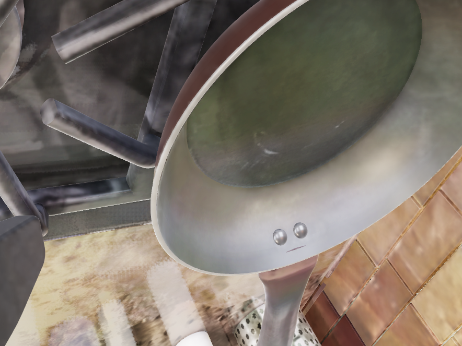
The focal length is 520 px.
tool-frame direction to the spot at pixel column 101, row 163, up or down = down
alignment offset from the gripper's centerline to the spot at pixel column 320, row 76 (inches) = right 1.2, down 1.1
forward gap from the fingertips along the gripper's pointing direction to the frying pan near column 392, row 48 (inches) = 7.4
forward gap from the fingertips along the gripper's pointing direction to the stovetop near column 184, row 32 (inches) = 6.0
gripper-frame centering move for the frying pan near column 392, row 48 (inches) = right 2.8, down 0.7
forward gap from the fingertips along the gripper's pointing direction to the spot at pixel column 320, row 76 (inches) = 6.6
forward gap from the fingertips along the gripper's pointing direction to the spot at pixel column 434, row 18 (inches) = 7.3
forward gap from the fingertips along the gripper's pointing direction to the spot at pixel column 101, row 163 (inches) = 8.2
